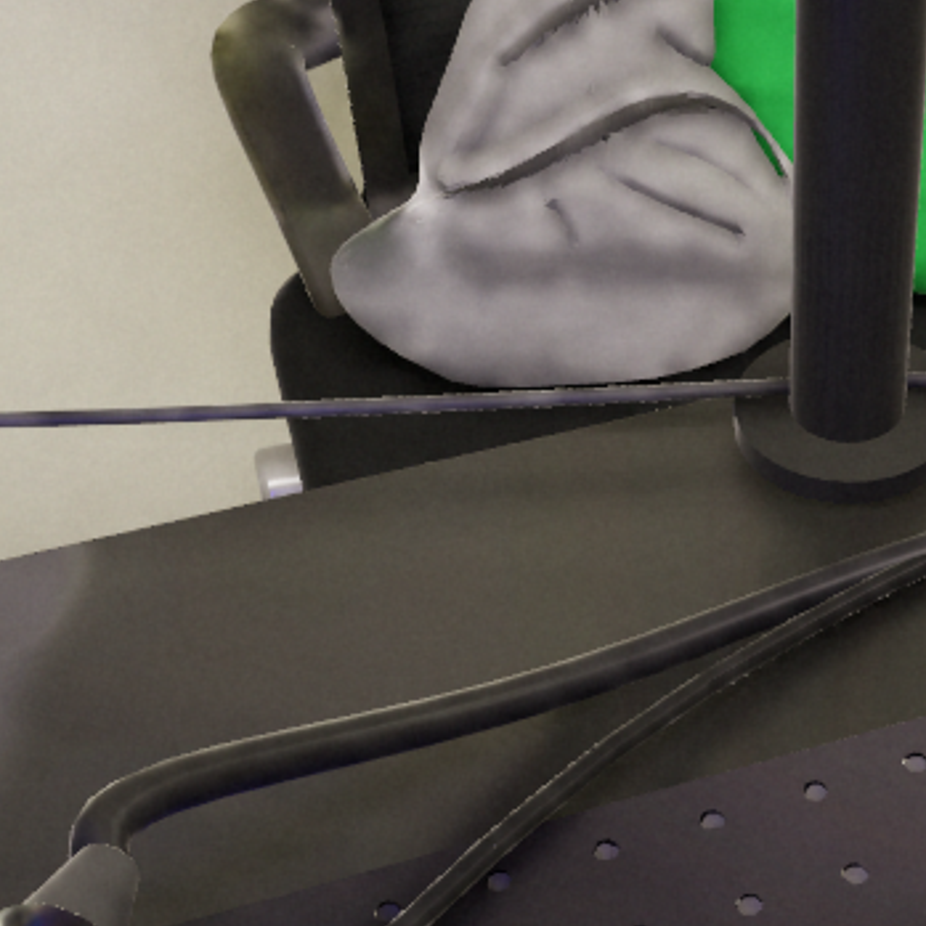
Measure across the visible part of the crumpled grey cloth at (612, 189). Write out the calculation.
Actual size ~ 22.0 cm
Endpoints: (506, 387), (713, 2)
Size in pixels = sqrt((713 - 506)**2 + (387 - 2)**2) = 437 px
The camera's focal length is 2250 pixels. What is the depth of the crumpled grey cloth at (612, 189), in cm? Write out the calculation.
Depth = focal length * actual size / size in pixels = 2250 * 22.0 / 437 = 113.3 cm
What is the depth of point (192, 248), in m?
1.43
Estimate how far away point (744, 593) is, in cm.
58.3
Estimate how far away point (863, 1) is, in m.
0.50
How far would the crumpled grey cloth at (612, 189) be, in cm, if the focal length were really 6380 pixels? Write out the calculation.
Depth = focal length * actual size / size in pixels = 6380 * 22.0 / 437 = 321.2 cm
